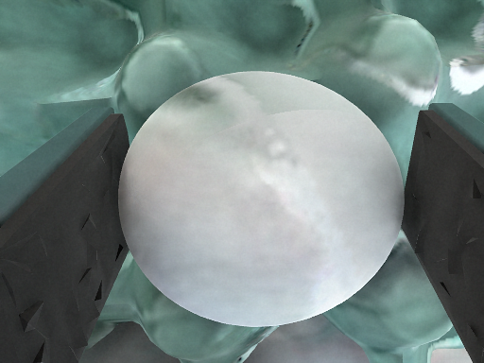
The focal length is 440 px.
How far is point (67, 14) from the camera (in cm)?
12.4
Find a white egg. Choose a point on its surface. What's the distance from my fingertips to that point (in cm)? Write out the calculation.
Where the fingertips would meet: pixel (268, 171), depth ~ 8.2 cm
White egg: pixel (265, 186), depth ~ 5.5 cm
Ahead = object depth - fingertip depth = 5.5 - 8.2 = -2.7 cm
Right of the fingertips ~ -0.2 cm
Down from the fingertips ~ 0.3 cm
Straight-line distance = sqrt(ahead**2 + right**2 + down**2) = sqrt((-2.7)**2 + (-0.2)**2 + 0.3**2) = 2.7 cm
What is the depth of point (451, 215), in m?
0.062
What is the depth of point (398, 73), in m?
0.085
